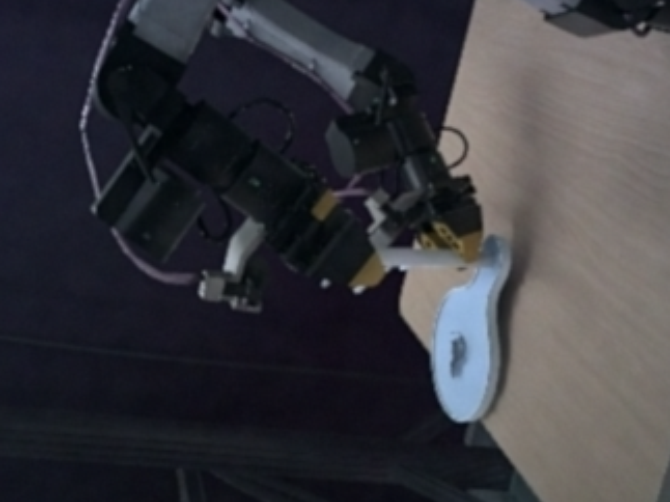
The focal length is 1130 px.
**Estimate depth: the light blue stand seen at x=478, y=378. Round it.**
140cm

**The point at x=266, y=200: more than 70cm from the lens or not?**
yes

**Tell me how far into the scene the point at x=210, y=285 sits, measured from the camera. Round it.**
93cm

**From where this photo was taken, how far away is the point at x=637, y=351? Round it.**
109cm

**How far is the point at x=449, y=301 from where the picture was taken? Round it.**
149cm

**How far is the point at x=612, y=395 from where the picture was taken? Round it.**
113cm

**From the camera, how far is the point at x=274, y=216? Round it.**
92cm

